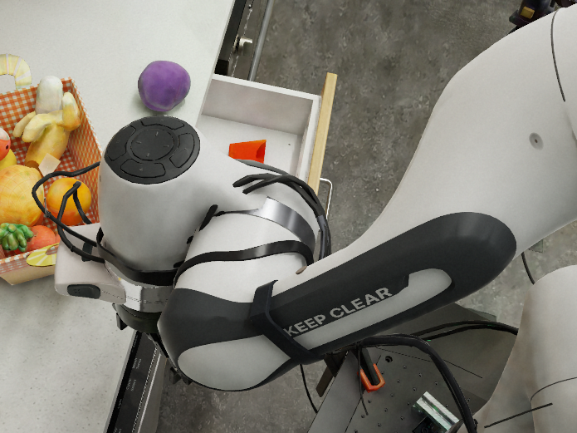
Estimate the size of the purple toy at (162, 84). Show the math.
True size ≈ 8.0 cm
Endpoints: (144, 103), (181, 66)
Size in the image = sqrt((181 - 144)^2 + (103 - 66)^2) = 52 px
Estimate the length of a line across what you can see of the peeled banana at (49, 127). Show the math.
True size ≈ 6.3 cm
Endpoints: (26, 115), (68, 138)
Size in the image = sqrt((68 - 26)^2 + (138 - 115)^2) = 48 px
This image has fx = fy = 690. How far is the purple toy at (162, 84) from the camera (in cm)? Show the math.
Depth = focal length * true size / size in the image = 690 * 8.0 / 52 = 106.2 cm
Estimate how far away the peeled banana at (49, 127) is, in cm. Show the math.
Depth = focal length * true size / size in the image = 690 * 6.3 / 48 = 90.6 cm
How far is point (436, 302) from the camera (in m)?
0.407
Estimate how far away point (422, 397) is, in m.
0.976
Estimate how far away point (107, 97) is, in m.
1.069
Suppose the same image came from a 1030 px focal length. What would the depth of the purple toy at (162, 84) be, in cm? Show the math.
Depth = focal length * true size / size in the image = 1030 * 8.0 / 52 = 158.5 cm
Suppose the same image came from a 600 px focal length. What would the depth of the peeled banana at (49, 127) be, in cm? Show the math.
Depth = focal length * true size / size in the image = 600 * 6.3 / 48 = 78.8 cm
